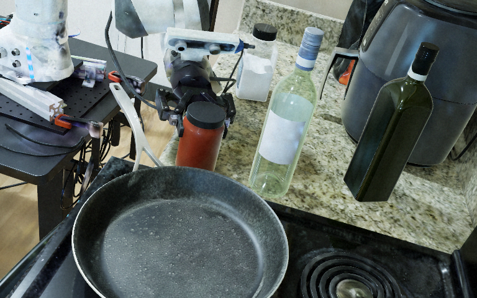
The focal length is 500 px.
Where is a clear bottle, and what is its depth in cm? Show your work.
Location: (286, 110)
Edge pixels: (267, 112), (309, 126)
Span in pixels = √((309 - 267)² + (126 - 112)²) = 44 px
True span ≈ 7.3 cm
Distance = focal length × true span / span in pixels = 500 × 7.3 / 44 = 83.0 cm
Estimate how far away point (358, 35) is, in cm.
131.4
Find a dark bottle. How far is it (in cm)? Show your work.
Location: (389, 149)
Edge pixels: (363, 202), (423, 58)
Span in pixels = √((423 - 363)² + (202 - 58)²) = 156 px
True span ≈ 28.3 cm
Distance = focal length × true span / span in pixels = 500 × 28.3 / 156 = 90.7 cm
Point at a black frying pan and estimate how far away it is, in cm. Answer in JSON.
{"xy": [142, 229], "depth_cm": 68.8}
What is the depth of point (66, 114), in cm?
115.4
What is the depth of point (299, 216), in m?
0.786
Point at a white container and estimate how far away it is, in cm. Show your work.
Location: (254, 85)
Edge pixels: (249, 99), (263, 40)
Span in pixels = √((263 - 249)² + (99 - 40)²) = 61 px
True span ≈ 14.4 cm
Distance = focal length × true span / span in pixels = 500 × 14.4 / 61 = 118.0 cm
